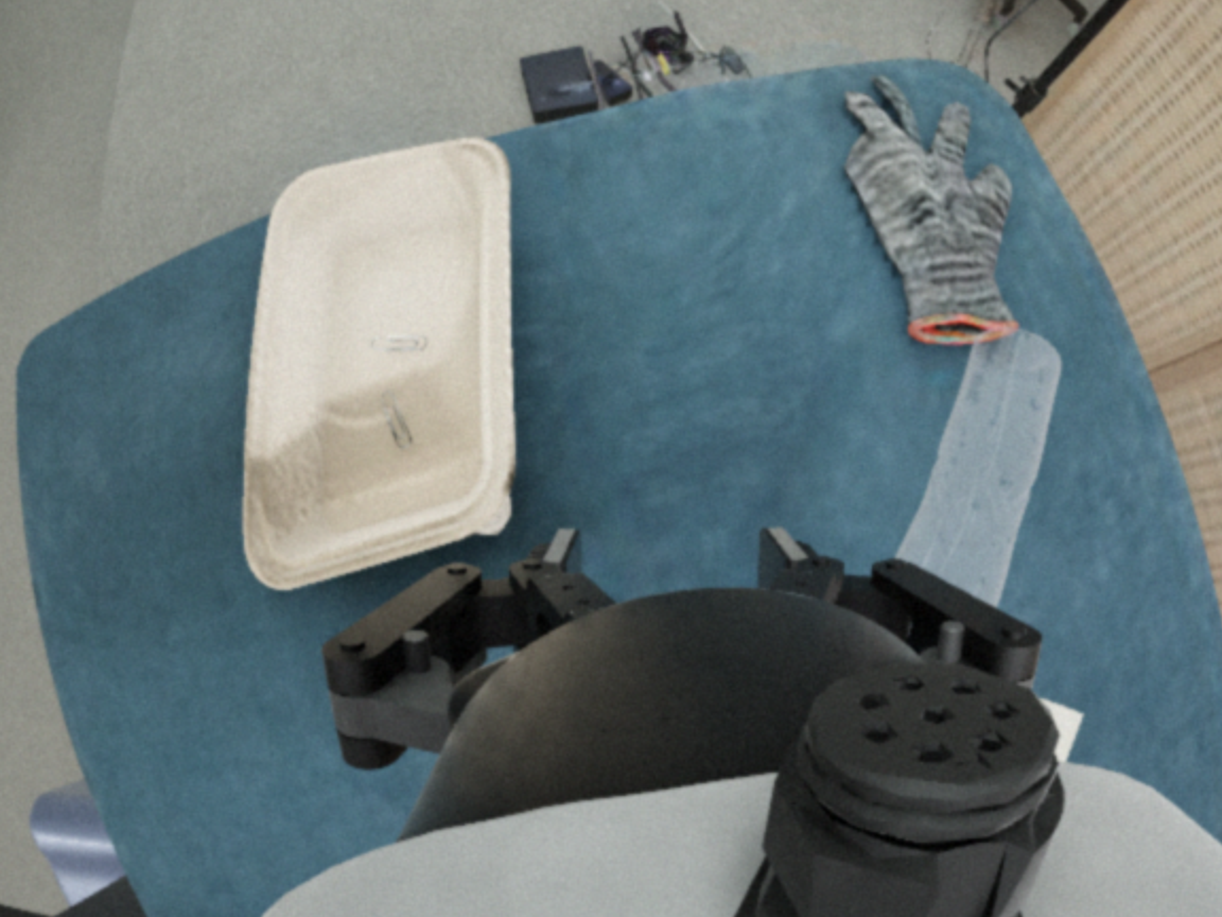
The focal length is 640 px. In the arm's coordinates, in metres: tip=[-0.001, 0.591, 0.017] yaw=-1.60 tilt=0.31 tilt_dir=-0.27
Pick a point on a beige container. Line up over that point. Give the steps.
Beige container: pixel (393, 260)
Going straight down, the gripper lands at: (645, 559)
Gap right in the image ≈ -0.133 m
Gap up in the image ≈ 0.147 m
Image right, in the arm's axes = (cos(yaw), sin(yaw)) = (cos(-1.60), sin(-1.60)) = (-0.029, -1.000)
Image up, in the arm's axes = (-sin(yaw), cos(yaw)) = (1.000, -0.029)
Move = gap right × image right + gap up × image up = -0.133 × (-0.029, -1.000) + 0.147 × (1.000, -0.029) = (0.151, 0.129) m
New position = tip + move = (-0.001, 0.591) + (0.151, 0.129) = (0.150, 0.720) m
Length of the move = √(0.151² + 0.129²) = 0.199 m
Lined up to begin with (within 0.02 m)? 0.199 ≥ 0.02, so no
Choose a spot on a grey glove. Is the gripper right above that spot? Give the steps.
Grey glove: pixel (940, 285)
Going straight down, the gripper lands at: (645, 559)
Gap right in the image ≈ 0.163 m
Gap up in the image ≈ 0.141 m
Image right, in the arm's axes = (cos(yaw), sin(yaw)) = (cos(-1.60), sin(-1.60)) = (-0.029, -1.000)
Image up, in the arm's axes = (-sin(yaw), cos(yaw)) = (1.000, -0.029)
Move = gap right × image right + gap up × image up = 0.163 × (-0.029, -1.000) + 0.141 × (1.000, -0.029) = (0.136, -0.167) m
New position = tip + move = (-0.001, 0.591) + (0.136, -0.167) = (0.135, 0.424) m
Length of the move = √(0.136² + (-0.167)²) = 0.215 m
Lined up (within 0.02 m)? 0.215 ≥ 0.02, so no
